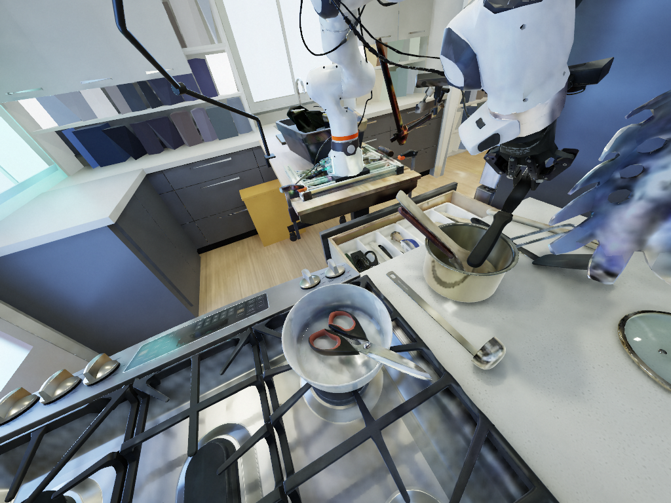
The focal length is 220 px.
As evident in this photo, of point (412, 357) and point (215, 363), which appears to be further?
point (215, 363)

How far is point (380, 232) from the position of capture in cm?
91.0

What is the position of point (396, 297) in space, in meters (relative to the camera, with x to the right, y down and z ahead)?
(0.143, 0.106, 0.515)

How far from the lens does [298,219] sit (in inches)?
40.23

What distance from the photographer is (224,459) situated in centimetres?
32.9

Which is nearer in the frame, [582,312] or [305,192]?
[582,312]

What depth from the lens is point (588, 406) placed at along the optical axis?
32.8cm

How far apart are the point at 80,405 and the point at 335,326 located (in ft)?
1.590

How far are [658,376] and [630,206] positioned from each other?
0.456 metres

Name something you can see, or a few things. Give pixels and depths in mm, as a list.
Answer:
- cast iron stove grate [498,439]: 279 mm
- range knob [8,405]: 400 mm
- silver saucepan [464,286]: 440 mm

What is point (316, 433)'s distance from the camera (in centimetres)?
36.9

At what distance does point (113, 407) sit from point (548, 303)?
83.2 centimetres

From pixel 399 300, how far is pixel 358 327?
176 millimetres

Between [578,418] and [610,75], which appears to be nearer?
[578,418]

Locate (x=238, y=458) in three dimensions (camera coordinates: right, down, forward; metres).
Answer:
(-0.132, 0.281, 0.301)

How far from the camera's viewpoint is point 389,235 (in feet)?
3.074

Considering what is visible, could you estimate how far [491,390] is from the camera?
1.174 feet

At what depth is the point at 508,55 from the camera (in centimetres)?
25.4
